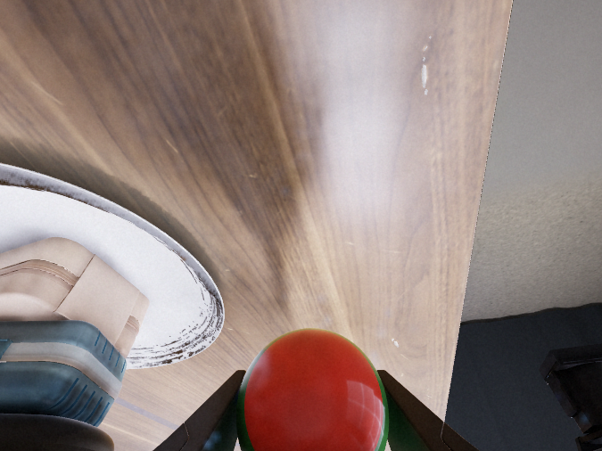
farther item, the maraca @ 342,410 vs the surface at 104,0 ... surface at 104,0
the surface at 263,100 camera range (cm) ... 14.9
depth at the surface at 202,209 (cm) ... 19.6
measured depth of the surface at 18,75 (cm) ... 14.0
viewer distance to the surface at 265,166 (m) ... 0.174
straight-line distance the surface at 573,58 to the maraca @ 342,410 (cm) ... 131.2
